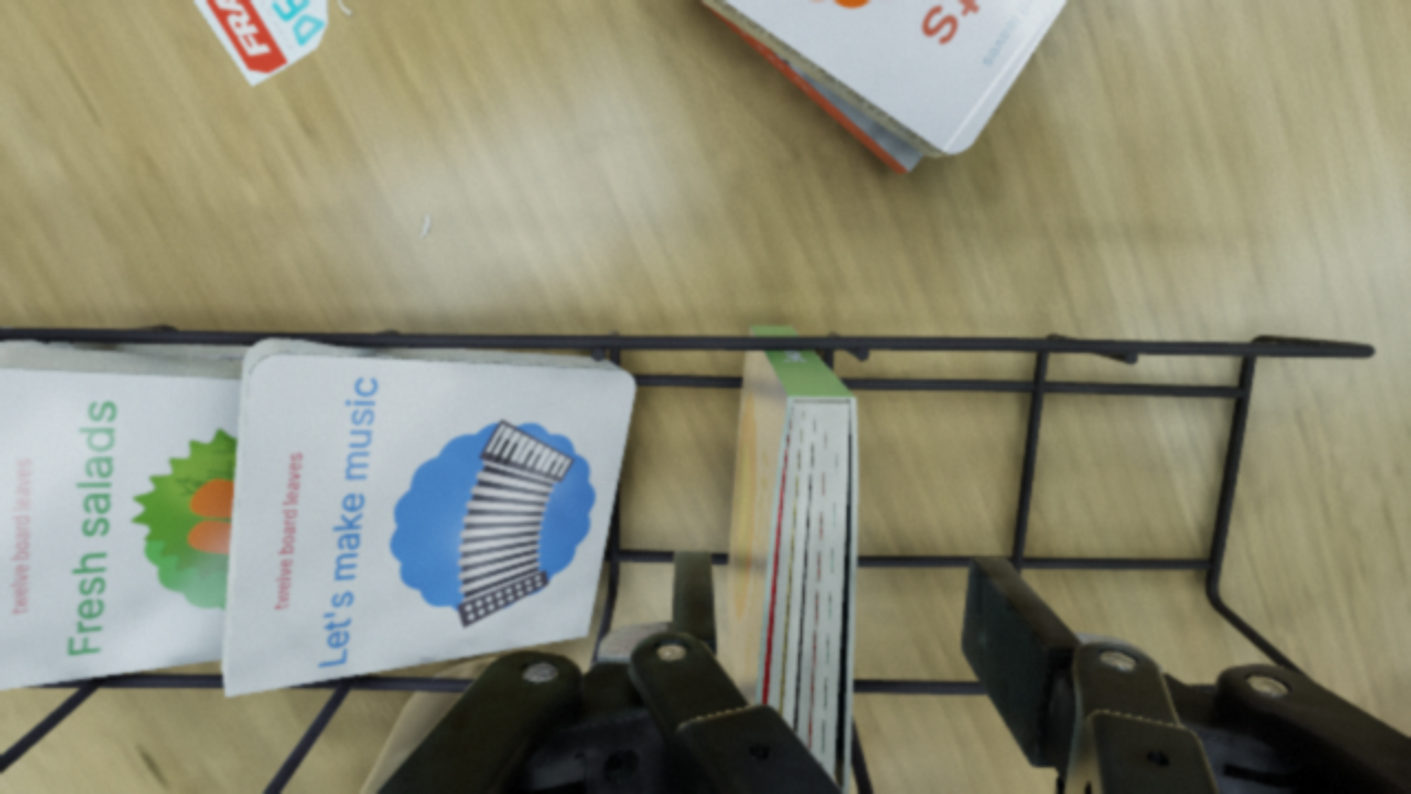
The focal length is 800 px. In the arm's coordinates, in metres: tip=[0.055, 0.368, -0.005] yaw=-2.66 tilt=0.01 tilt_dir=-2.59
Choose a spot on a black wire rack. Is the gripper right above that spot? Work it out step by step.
Black wire rack: pixel (1293, 349)
Where the gripper would land: (784, 457)
Gap right in the picture ≈ 0.119 m
Gap up in the picture ≈ 0.047 m
Picture right, in the arm's axes = (cos(yaw), sin(yaw)) = (cos(-2.66), sin(-2.66)) = (-0.886, -0.463)
Picture up, in the arm's axes = (-sin(yaw), cos(yaw)) = (0.463, -0.886)
Move = gap right × picture right + gap up × picture up = 0.119 × (-0.886, -0.463) + 0.047 × (0.463, -0.886) = (-0.084, -0.097) m
New position = tip + move = (0.055, 0.368) + (-0.084, -0.097) = (-0.029, 0.271) m
Length of the move = √((-0.084)² + (-0.097)²) = 0.128 m
Lined up (within 0.02 m)? 0.128 ≥ 0.02, so no
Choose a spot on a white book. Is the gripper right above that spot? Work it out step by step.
White book: pixel (426, 539)
Where the gripper would land: (784, 457)
Gap right in the picture ≈ -0.101 m
Gap up in the picture ≈ -0.010 m
Picture right, in the arm's axes = (cos(yaw), sin(yaw)) = (cos(-2.66), sin(-2.66)) = (-0.886, -0.463)
Picture up, in the arm's axes = (-sin(yaw), cos(yaw)) = (0.463, -0.886)
Move = gap right × picture right + gap up × picture up = -0.101 × (-0.886, -0.463) + (-0.010) × (0.463, -0.886) = (0.085, 0.056) m
New position = tip + move = (0.055, 0.368) + (0.085, 0.056) = (0.140, 0.424) m
Length of the move = √(0.085² + 0.056²) = 0.102 m
Lined up (within 0.02 m)? 0.102 ≥ 0.02, so no
